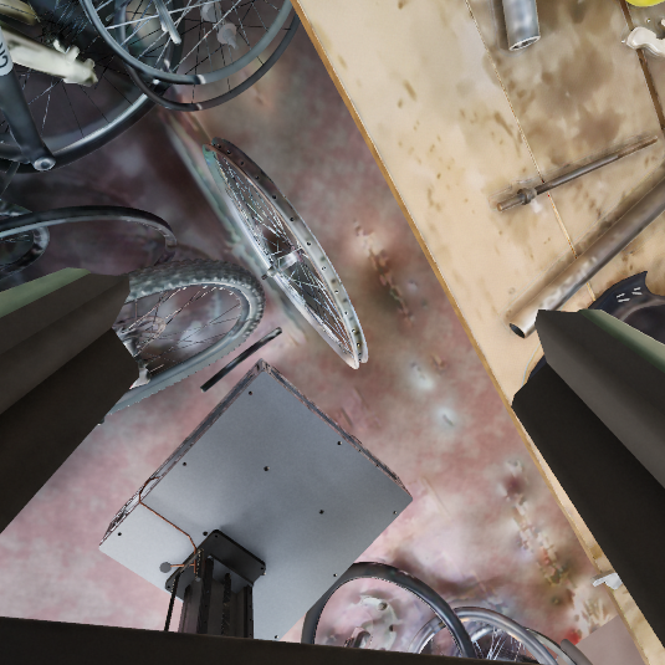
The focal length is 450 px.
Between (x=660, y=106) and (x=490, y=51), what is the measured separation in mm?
201

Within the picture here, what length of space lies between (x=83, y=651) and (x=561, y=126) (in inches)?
22.07

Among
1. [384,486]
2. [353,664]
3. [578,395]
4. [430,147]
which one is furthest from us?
[384,486]

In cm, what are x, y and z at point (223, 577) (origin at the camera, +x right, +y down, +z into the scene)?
(-26.0, 58.3, 104.7)

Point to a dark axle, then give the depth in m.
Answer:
(526, 198), 0.463 m

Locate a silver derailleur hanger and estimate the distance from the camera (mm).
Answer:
(633, 41), 464 mm

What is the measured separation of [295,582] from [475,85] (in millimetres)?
1154

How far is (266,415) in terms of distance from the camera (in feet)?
3.472

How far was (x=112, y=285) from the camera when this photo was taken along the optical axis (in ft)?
0.258

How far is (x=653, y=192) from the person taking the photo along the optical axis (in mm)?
485

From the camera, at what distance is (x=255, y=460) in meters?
1.072

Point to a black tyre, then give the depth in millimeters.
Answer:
[466,651], 1348 millimeters

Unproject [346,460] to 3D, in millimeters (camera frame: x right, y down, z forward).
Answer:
(33, 322, 1117)

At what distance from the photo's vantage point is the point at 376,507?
1155 mm

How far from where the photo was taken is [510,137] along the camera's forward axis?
465 millimetres

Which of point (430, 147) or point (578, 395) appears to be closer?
point (578, 395)

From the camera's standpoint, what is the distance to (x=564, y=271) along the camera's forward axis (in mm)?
486

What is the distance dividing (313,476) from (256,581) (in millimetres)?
313

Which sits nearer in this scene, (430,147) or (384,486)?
(430,147)

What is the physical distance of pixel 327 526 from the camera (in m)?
1.138
